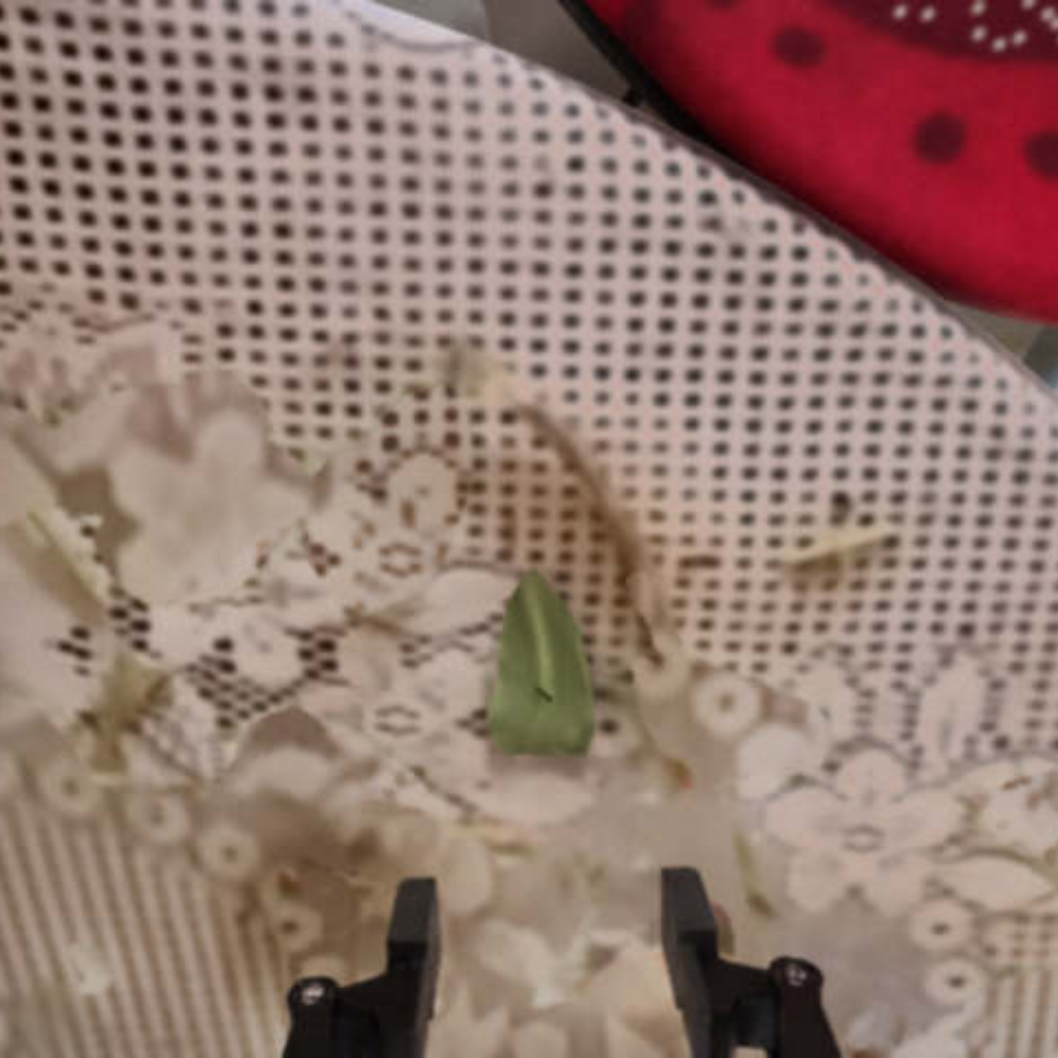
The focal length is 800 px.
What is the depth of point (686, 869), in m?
0.166
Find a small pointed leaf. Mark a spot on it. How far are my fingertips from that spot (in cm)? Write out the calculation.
Where the fingertips would meet: pixel (550, 921), depth ≈ 16.5 cm
Small pointed leaf: pixel (563, 710), depth ≈ 23.8 cm
Ahead = object depth - fingertip depth = 23.8 - 16.5 = 7.3 cm
Right of the fingertips ≈ 0.7 cm
Down from the fingertips ≈ -2.7 cm
Distance = √(ahead² + right² + down²) = √(7.3² + 0.7² + (-2.7)²) = 7.8 cm
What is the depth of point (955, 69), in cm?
20.0
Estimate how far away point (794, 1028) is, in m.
0.128
